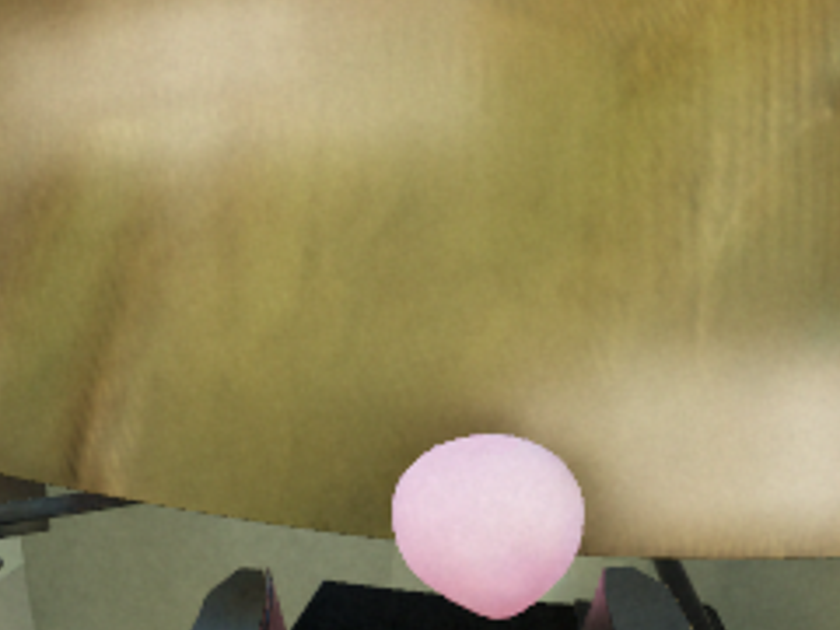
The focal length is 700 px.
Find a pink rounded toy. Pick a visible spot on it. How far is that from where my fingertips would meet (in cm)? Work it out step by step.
Where the fingertips would meet: at (439, 610), depth ≈ 11.4 cm
Pink rounded toy: at (516, 495), depth ≈ 13.4 cm
Forward = object depth - fingertip depth = 13.4 - 11.4 = 2.0 cm
Right of the fingertips ≈ 1.6 cm
Down from the fingertips ≈ -1.6 cm
Total distance = √(forward² + right² + down²) = √(2.0² + 1.6² + (-1.6)²) = 3.0 cm
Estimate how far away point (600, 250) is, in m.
0.161
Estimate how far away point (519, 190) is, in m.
0.163
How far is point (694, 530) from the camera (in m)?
0.165
